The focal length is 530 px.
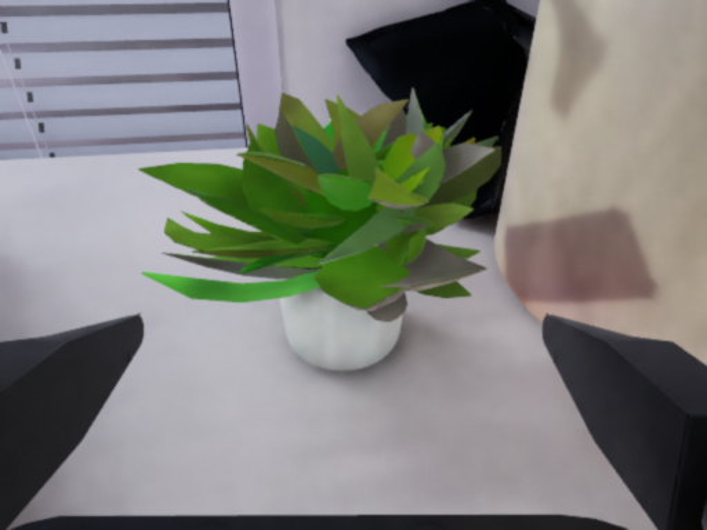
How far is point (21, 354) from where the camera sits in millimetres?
92

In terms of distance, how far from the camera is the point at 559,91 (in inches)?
7.60

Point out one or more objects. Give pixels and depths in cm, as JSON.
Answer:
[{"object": "small green plant", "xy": [377, 209], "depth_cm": 17.1}]

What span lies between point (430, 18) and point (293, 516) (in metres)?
0.333

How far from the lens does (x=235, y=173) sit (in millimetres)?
194

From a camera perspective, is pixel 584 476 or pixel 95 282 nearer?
pixel 584 476

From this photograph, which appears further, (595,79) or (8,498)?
(595,79)

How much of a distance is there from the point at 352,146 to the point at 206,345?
114mm

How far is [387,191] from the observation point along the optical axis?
0.499 feet

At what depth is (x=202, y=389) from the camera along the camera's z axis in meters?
0.207

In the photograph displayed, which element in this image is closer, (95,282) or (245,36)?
(95,282)

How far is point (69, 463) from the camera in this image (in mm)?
182

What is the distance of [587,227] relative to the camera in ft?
0.645

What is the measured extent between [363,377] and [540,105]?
5.04 inches

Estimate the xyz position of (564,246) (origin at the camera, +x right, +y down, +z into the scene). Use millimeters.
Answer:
(83, -7, 209)

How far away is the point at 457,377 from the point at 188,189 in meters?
0.125

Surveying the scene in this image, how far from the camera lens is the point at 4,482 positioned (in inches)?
3.11

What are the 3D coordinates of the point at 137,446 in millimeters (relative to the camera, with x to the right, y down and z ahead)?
(-76, 64, 187)
